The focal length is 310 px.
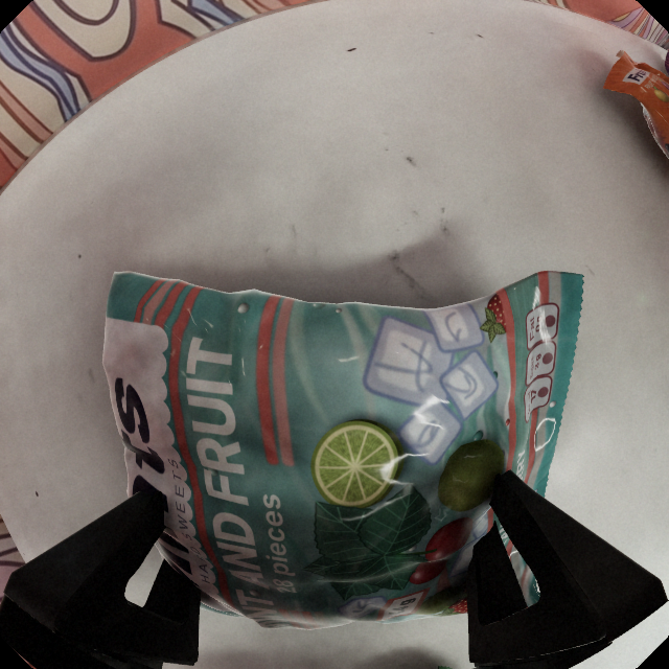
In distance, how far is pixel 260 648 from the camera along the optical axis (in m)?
0.09

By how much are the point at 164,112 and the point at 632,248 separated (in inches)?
10.16

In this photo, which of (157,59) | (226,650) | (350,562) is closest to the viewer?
(350,562)

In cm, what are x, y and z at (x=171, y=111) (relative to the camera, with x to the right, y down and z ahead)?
(-8.5, -11.7, 11.7)

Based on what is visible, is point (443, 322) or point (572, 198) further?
point (572, 198)

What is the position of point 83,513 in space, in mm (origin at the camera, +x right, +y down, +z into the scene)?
(-126, 90, 100)

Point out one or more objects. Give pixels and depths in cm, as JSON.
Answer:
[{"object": "teal snack bag", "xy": [269, 521], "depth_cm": 5.8}]

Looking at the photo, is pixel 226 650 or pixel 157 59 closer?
pixel 226 650

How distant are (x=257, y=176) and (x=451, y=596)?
0.562 ft

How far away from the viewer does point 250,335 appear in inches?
2.39

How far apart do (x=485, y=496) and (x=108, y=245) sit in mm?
171

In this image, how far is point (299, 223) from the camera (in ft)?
0.36

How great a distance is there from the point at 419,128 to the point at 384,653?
0.24 metres

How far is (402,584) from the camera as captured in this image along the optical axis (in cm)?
6.5

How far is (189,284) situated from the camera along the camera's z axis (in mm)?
68

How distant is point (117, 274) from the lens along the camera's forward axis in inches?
2.67

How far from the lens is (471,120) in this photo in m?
0.11

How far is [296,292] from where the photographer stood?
106 mm
